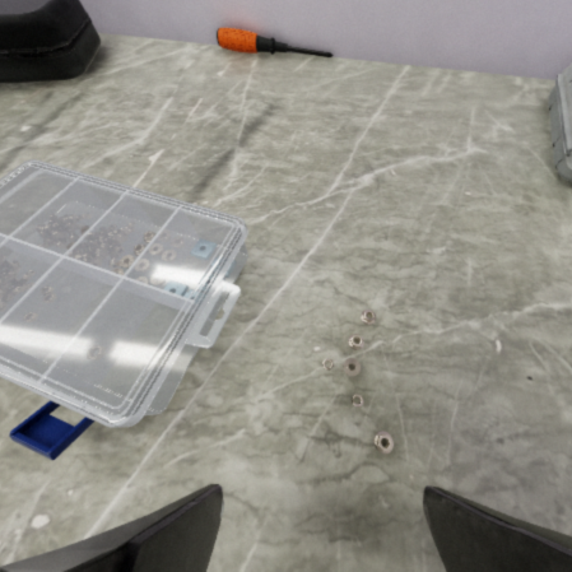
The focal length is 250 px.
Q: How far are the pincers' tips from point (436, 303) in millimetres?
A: 147
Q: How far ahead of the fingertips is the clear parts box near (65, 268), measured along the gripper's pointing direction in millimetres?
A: 77
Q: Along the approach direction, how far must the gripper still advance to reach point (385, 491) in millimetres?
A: 35
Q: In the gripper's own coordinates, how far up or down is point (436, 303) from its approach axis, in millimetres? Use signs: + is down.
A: -33
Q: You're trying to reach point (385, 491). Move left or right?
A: right
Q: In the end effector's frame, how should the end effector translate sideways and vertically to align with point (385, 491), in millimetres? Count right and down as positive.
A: [37, 51]
